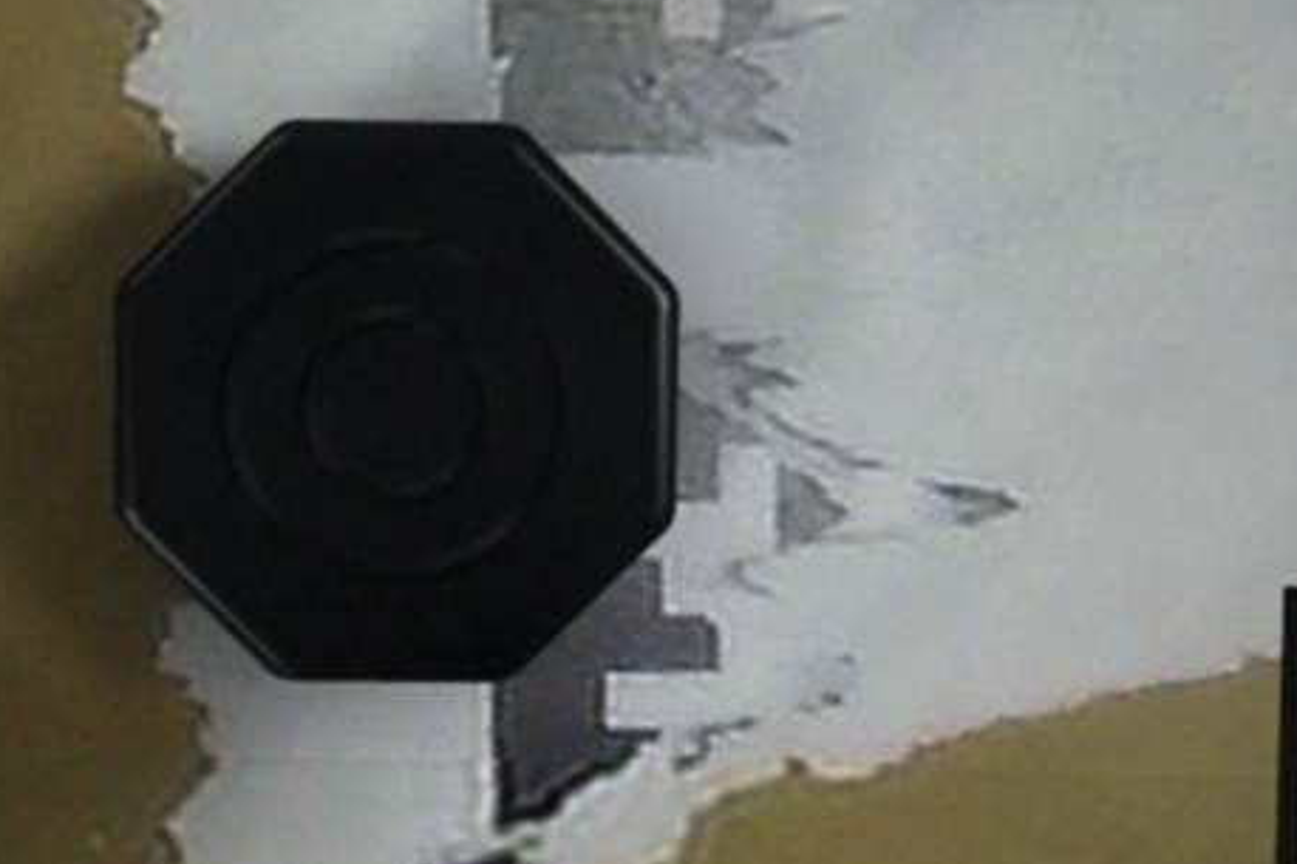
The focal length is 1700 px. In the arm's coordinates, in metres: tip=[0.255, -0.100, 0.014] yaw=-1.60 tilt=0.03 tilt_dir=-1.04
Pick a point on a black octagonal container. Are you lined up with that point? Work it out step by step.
Black octagonal container: pixel (324, 366)
Spot straight below the gripper: (584, 559)
Offset right in the picture ≈ -0.023 m
Offset up in the picture ≈ 0.017 m
Picture right, in the arm's axes = (cos(yaw), sin(yaw)) = (cos(-1.60), sin(-1.60)) = (-0.029, -1.000)
Picture up, in the arm's axes = (-sin(yaw), cos(yaw)) = (1.000, -0.029)
Move = offset right × picture right + offset up × picture up = -0.023 × (-0.029, -1.000) + 0.017 × (1.000, -0.029) = (0.018, 0.023) m
Target = tip + move = (0.255, -0.100) + (0.018, 0.023) = (0.273, -0.077) m
Distance to move = √(0.018² + 0.023²) = 0.029 m
Lined up (within 0.02 m)? 0.029 ≥ 0.02, so no
